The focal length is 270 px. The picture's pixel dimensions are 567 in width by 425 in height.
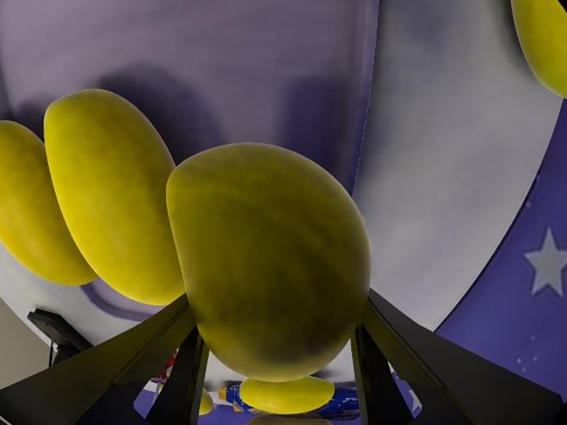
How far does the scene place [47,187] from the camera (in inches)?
3.81

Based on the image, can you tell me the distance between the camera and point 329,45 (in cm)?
9.2

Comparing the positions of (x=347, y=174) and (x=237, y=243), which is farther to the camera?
(x=347, y=174)

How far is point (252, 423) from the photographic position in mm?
315

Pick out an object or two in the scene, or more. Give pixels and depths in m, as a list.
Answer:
- yellow mango [279, 222]: 0.052 m

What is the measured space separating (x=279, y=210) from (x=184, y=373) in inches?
2.72

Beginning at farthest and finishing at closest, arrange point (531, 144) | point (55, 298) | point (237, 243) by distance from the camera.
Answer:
1. point (55, 298)
2. point (531, 144)
3. point (237, 243)

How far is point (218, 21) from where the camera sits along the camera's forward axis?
0.280 feet

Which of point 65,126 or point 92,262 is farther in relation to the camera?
point 92,262

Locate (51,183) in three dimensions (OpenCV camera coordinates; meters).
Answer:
(-0.116, -0.014, 0.099)

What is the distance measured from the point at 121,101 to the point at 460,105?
15.0cm

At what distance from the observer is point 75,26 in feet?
0.26

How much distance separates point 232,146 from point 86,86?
0.10m

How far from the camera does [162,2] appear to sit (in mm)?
78

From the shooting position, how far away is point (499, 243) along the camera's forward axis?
163mm

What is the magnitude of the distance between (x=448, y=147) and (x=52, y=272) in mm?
226

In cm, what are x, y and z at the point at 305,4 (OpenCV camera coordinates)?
(0.9, -7.9, 8.2)

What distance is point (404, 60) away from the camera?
95 millimetres
